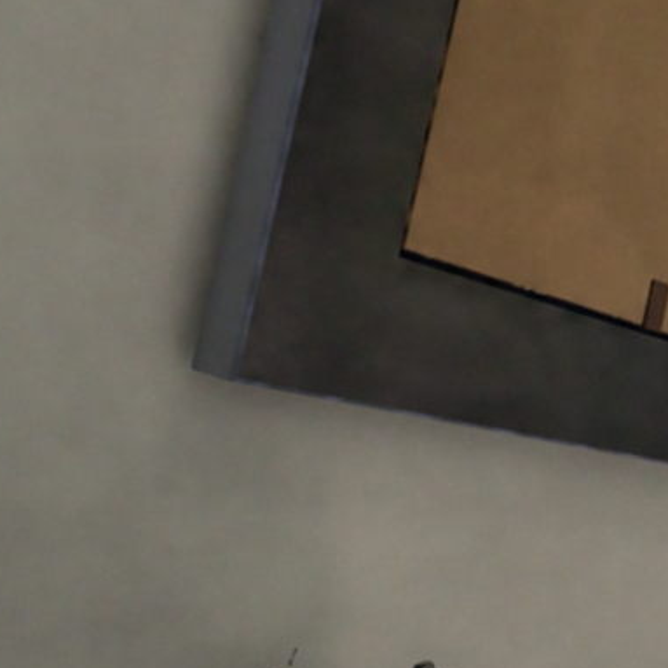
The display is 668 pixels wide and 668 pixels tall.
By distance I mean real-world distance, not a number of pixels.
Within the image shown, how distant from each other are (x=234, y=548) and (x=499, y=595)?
0.051 m

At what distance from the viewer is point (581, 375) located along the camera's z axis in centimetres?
13.1

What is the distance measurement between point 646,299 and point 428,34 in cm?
5.7

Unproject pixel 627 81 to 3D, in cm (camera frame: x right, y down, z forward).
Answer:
(4.4, -3.8, 13.2)

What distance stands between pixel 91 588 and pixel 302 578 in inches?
1.19

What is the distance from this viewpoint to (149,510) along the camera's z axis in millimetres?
110

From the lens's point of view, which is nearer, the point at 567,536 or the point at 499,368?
the point at 499,368

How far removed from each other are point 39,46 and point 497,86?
0.059 metres

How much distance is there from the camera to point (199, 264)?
111 mm

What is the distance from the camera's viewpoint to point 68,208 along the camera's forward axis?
4.03 inches

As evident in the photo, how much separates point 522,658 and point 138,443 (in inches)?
3.14

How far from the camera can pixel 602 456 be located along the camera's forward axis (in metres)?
0.154

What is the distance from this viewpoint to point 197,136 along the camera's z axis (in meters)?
0.110

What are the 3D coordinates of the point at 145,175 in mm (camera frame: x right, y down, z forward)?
(-23, -19, 107)

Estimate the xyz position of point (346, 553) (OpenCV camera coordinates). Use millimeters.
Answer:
(2, 32, 126)

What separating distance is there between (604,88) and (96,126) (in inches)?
2.91

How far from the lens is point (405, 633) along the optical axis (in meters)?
0.133

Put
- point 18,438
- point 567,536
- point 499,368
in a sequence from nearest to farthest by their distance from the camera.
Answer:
1. point 18,438
2. point 499,368
3. point 567,536

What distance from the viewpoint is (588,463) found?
15.3 centimetres

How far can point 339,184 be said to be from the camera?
105 millimetres

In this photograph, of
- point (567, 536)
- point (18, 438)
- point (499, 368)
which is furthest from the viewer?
point (567, 536)

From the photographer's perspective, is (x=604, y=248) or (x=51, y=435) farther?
(x=604, y=248)
